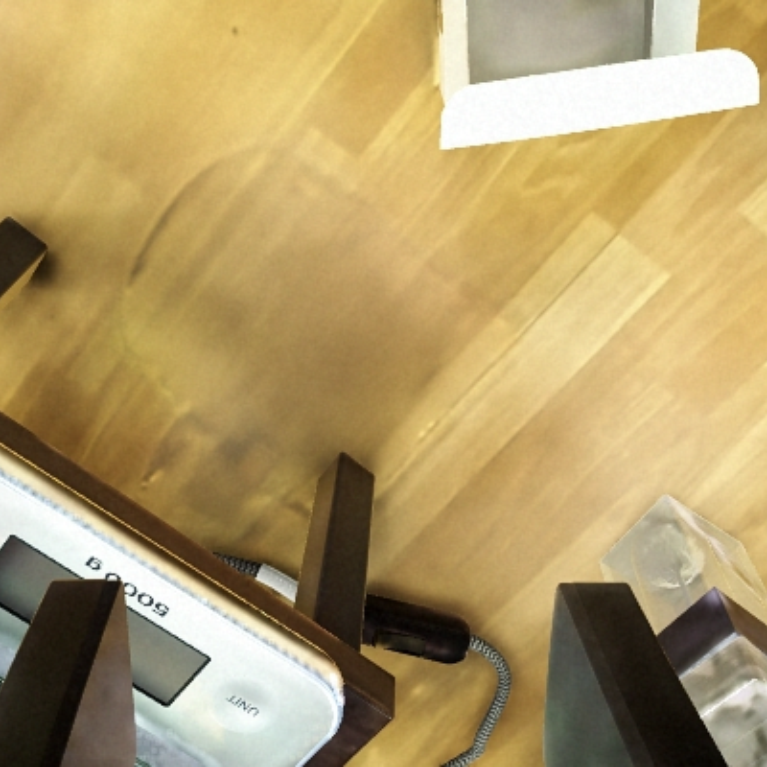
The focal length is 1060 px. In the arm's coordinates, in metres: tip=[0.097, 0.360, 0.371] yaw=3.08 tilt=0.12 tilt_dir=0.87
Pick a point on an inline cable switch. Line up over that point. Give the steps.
Inline cable switch: pixel (451, 643)
Going straight down, the gripper lands at: (383, 104)
Error right in the image ≈ 0.036 m
Error up in the image ≈ -0.228 m
Image right, in the arm's axes = (cos(yaw), sin(yaw)) = (cos(3.08), sin(3.08)) = (-0.998, 0.062)
Image up, in the arm's axes = (-sin(yaw), cos(yaw)) = (-0.062, -0.998)
Move = error right × image right + error up × image up = 0.036 × (-0.998, 0.062) + (-0.228) × (-0.062, -0.998) = (-0.022, 0.230) m
Target = tip + move = (0.097, 0.360) + (-0.022, 0.230) = (0.075, 0.590) m
Length of the move = √((-0.022)² + 0.230²) = 0.231 m
Lined up before moving (within 0.02 m)? 0.231 ≥ 0.02, so no
